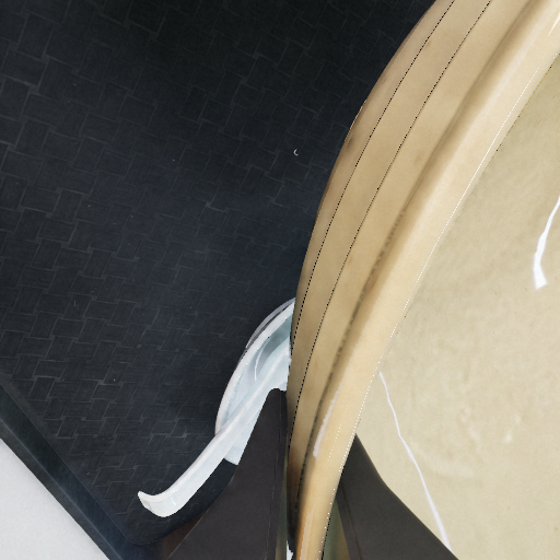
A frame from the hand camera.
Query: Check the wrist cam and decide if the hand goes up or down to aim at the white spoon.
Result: Down
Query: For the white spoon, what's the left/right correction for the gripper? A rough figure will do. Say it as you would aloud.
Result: Left by five centimetres
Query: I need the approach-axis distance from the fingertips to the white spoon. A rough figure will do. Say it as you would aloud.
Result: Fifteen centimetres
